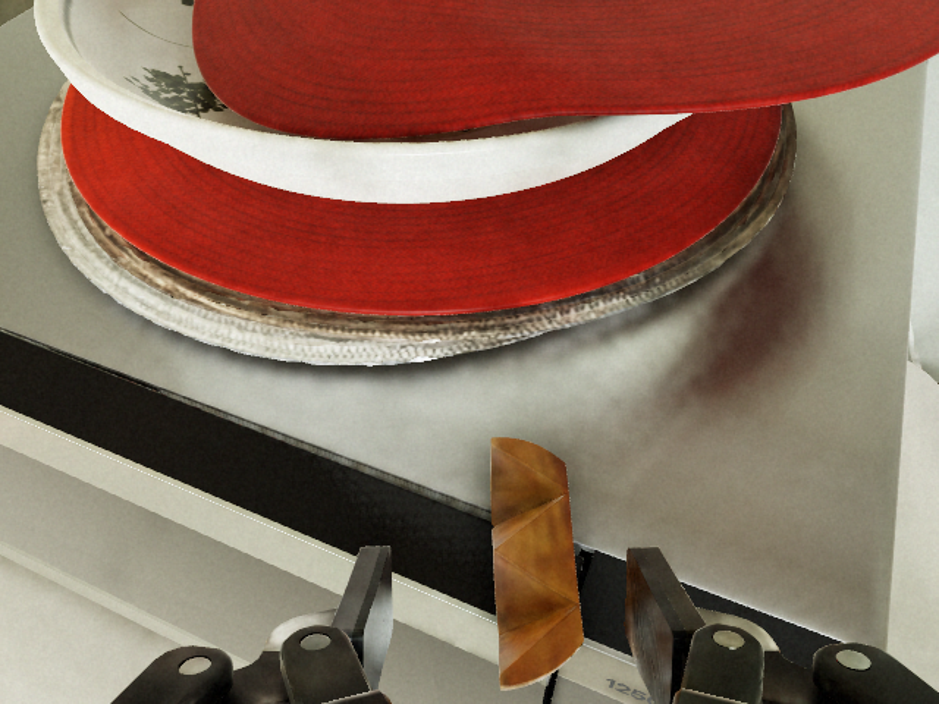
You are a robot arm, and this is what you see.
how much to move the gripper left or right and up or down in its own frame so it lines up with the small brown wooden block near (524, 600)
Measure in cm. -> Move the gripper 0.7 centimetres right and 2.6 centimetres down.
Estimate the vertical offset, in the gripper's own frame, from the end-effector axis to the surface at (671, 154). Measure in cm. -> For the arm to point straight at the surface at (671, 154), its up/down shift in the gripper's frame is 11.1 centimetres up.
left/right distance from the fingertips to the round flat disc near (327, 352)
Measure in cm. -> Close to 6.3 centimetres left.
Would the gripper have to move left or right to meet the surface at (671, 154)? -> The surface at (671, 154)? right.
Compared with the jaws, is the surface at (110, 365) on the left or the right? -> Left, no doubt.
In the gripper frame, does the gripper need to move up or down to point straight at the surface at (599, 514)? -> For pointing at the surface at (599, 514), the required vertical shift in the gripper frame is down.
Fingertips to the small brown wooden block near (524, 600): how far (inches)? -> 1.8 inches, roughly.
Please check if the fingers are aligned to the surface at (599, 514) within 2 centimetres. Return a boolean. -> False
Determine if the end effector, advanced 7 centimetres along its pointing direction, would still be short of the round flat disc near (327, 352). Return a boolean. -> True
